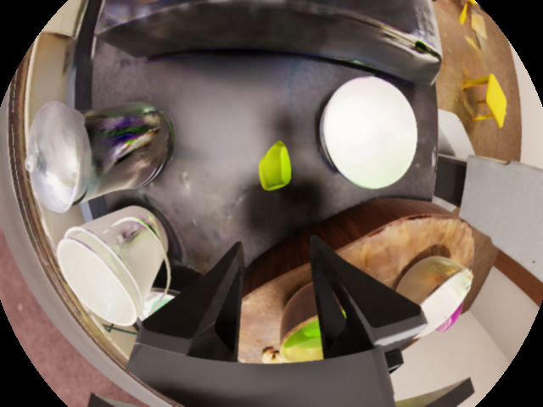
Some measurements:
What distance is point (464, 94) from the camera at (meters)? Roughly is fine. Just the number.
0.78
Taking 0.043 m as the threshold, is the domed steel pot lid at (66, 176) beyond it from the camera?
yes
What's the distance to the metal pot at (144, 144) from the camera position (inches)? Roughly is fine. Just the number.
6
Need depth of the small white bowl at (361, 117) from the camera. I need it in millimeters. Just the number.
208
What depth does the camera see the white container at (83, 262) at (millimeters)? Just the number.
174
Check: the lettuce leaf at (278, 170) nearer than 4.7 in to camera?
no
